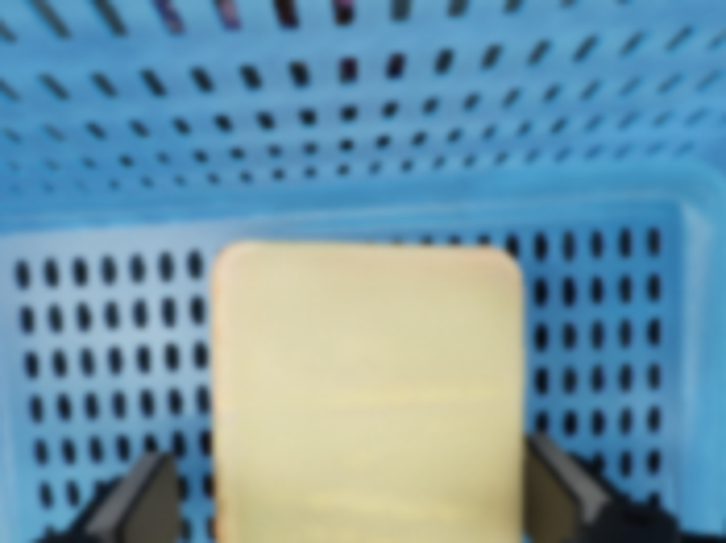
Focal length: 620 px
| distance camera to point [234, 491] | 13.3 centimetres |
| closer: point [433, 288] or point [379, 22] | Point [379, 22] |
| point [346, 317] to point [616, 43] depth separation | 3.3 centimetres |
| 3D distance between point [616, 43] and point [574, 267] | 7.6 centimetres |
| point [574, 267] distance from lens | 16.5 centimetres |
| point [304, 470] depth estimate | 13.4 centimetres |
